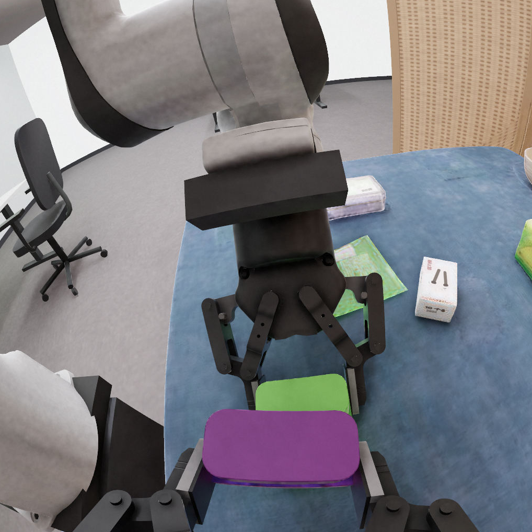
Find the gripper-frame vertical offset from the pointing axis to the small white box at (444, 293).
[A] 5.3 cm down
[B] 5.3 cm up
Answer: B
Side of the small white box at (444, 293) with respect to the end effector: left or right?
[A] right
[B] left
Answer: A
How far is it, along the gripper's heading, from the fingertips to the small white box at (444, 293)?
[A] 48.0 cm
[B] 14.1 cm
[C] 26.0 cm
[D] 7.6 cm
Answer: B
